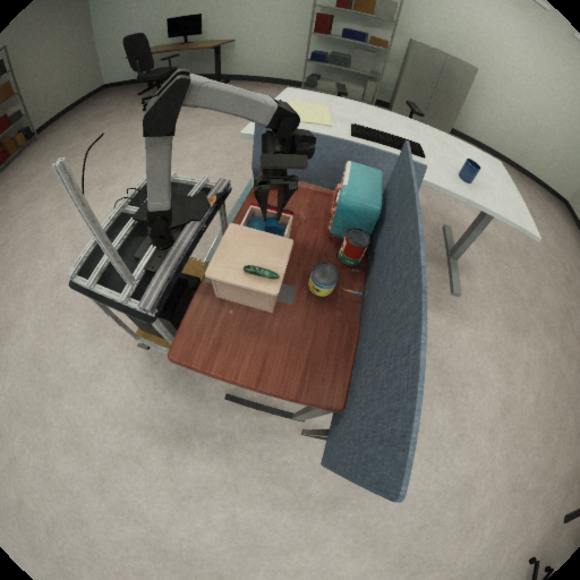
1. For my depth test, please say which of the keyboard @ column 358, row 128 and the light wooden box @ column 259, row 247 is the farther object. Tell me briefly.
Looks like the keyboard.
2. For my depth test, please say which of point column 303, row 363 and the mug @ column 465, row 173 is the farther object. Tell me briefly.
Looks like the mug @ column 465, row 173.
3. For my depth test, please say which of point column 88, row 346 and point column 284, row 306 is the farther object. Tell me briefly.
Looks like point column 88, row 346.
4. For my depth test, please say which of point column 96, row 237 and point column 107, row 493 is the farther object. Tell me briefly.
Looks like point column 107, row 493.
